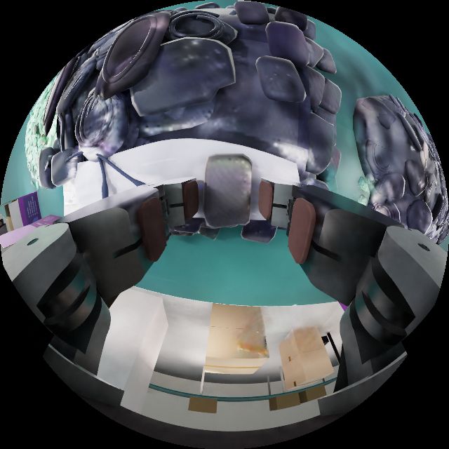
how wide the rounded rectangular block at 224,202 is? I'd put it at 5 cm.
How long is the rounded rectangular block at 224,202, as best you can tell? Maybe 7 cm.
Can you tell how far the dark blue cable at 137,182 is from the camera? Looks like 14 cm.
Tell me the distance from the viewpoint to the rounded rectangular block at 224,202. It's 14 cm away.
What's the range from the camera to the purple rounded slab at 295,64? 10 cm, roughly.
